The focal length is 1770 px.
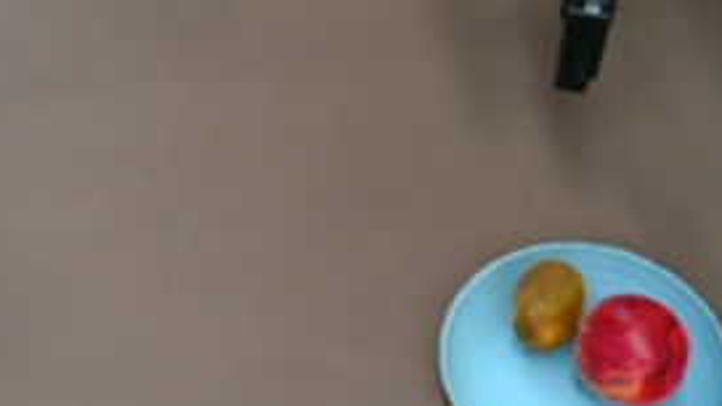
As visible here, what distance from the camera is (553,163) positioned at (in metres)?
1.344

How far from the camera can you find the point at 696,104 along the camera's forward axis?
54.67 inches

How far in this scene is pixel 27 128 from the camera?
4.365 feet

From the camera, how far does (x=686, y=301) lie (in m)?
1.246

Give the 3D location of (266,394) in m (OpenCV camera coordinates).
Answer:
(-0.064, 0.130, 1.204)

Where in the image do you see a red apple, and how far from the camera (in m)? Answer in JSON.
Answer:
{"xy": [609, 354], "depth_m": 1.168}

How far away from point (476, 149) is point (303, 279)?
7.06 inches

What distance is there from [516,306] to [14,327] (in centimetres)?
34.7

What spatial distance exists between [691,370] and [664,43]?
0.309 metres

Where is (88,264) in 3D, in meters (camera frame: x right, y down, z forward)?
(-0.195, 0.044, 1.259)

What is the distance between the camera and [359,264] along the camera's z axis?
1275 mm

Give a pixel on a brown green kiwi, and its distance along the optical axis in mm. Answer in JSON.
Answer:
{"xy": [534, 306], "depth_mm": 1204}

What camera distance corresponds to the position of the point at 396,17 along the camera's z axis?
142.5 centimetres

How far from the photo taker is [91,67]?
1372 mm

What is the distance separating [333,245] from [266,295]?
0.066m

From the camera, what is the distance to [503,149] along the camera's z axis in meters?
1.349
